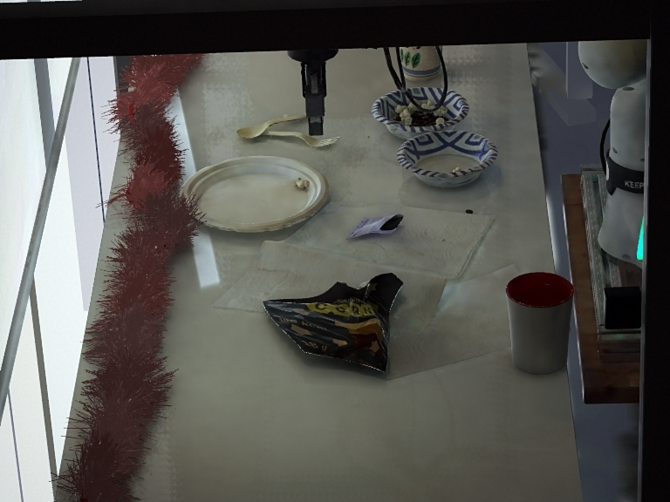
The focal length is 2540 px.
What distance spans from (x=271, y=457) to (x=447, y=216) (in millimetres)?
642

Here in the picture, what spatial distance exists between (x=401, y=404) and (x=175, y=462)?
308 mm

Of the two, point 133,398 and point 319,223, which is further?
point 319,223

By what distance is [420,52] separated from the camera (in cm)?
405.8

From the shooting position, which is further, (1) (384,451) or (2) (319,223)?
(2) (319,223)

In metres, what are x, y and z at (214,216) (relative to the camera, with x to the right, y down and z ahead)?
(-0.177, -0.051, 3.723)

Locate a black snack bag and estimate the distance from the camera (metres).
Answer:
[349, 330], 3.371 metres

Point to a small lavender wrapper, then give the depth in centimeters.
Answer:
(367, 223), 367.2 centimeters

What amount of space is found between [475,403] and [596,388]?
0.714ft

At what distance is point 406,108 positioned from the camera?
3.964 meters

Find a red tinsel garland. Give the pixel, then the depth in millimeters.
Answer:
[133, 370], 3334 millimeters

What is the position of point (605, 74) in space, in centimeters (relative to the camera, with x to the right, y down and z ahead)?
(36.4, -23.7, 340.9)

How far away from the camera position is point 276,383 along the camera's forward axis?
334.1 cm

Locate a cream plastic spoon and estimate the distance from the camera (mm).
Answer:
[250, 130], 3951 mm

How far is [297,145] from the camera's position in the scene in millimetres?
3916

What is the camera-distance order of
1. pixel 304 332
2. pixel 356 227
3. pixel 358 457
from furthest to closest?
pixel 356 227 → pixel 304 332 → pixel 358 457

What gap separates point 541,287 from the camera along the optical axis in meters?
3.350

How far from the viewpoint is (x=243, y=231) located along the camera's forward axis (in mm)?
3657

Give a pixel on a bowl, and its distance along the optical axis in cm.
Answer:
[444, 152], 385.9 cm

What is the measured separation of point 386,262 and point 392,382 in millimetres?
297

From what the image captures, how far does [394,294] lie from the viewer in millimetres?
3468

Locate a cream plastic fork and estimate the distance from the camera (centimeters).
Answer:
(315,141), 392.0 centimeters

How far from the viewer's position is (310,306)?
344.3cm
